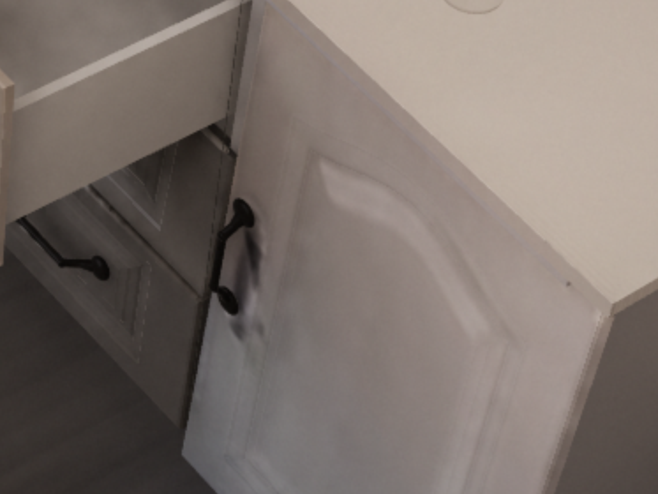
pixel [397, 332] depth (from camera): 2.50 metres.
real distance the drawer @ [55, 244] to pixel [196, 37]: 0.49 metres.
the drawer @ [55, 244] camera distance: 2.90 metres.
